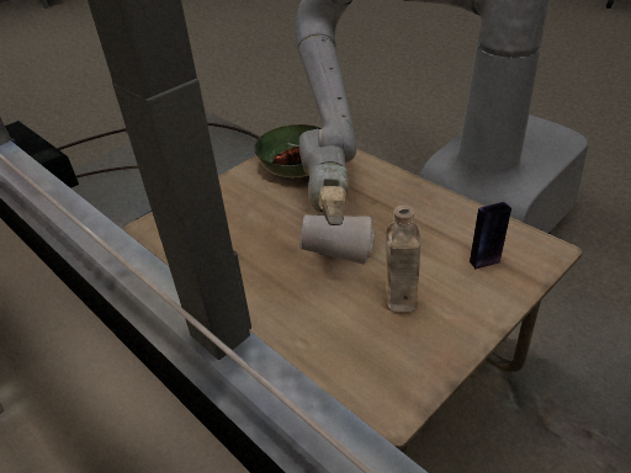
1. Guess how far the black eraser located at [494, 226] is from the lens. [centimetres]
103.5
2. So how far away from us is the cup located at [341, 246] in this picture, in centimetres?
99.2
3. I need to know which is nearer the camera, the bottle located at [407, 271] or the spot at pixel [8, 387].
spot at pixel [8, 387]
